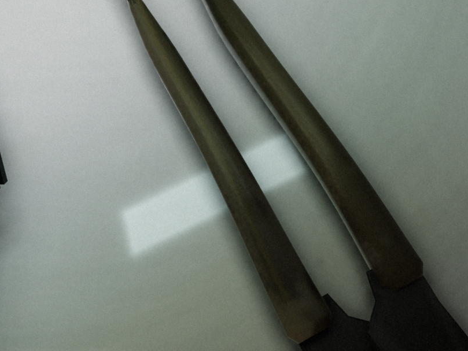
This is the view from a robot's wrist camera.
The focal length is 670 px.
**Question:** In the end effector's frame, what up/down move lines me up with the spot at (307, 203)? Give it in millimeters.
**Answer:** You'd move 18 mm down.

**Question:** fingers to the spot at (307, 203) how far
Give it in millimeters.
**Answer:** Close to 22 mm.

